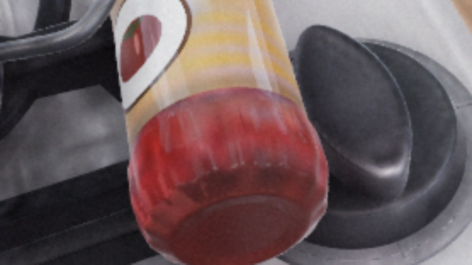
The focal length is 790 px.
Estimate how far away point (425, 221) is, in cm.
15.8
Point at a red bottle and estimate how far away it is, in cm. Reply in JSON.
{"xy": [255, 169], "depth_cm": 12.1}
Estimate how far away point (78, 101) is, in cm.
18.4
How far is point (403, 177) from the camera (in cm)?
14.7
